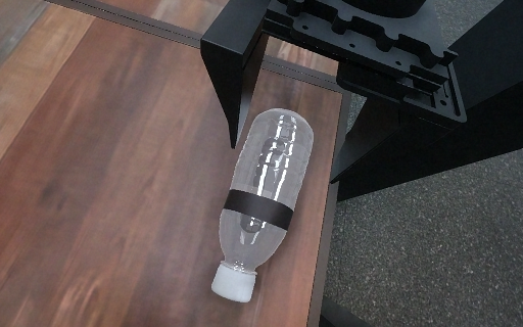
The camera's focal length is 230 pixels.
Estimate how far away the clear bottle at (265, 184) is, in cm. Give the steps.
True size ≈ 13.8 cm
Edge pixels: (239, 271), (289, 110)
Size in pixels = sqrt((289 - 239)^2 + (271 - 110)^2) = 169 px
Distance = focal length * true size / size in pixels = 230 * 13.8 / 169 = 18.8 cm
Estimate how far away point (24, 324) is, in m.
0.186
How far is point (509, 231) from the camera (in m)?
1.053
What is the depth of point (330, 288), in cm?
88.4
